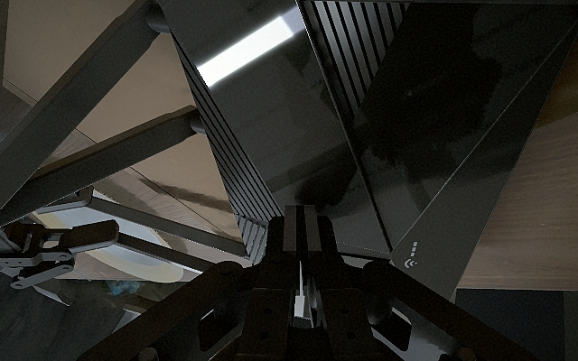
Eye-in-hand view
I'm aiming for the surface at (552, 289): left or right from here?
right
Tell me the sideways distance I'd have to cover to line up with the surface at (234, 132). (Unit: centimetres)
left: 2.8 centimetres
What's the fingertip-to-target distance if the target is the surface at (271, 197)? (Unit: centimetres)
about 2.6 centimetres
how far do I still have to push forward to be even with the surface at (234, 132)
(Unit: centimetres)
about 1.0 centimetres
What's the distance to the surface at (552, 289) from the camera position? (Unit: centimetres)
about 32.9 centimetres
